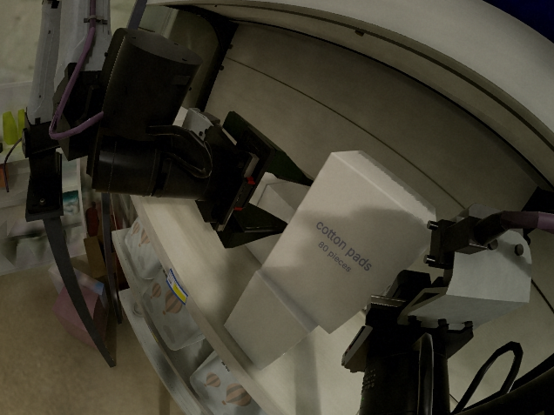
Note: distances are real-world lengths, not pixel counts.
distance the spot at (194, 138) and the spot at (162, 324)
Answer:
65.5 cm
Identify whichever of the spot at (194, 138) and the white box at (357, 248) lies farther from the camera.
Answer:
the white box at (357, 248)
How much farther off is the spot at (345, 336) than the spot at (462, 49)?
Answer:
31.1 cm
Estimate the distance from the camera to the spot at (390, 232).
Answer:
16.7 cm
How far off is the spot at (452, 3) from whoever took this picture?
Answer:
7.8 cm
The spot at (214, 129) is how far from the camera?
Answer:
22.1 cm
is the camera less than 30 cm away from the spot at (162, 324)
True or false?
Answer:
false
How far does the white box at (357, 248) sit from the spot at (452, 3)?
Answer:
19.3 cm
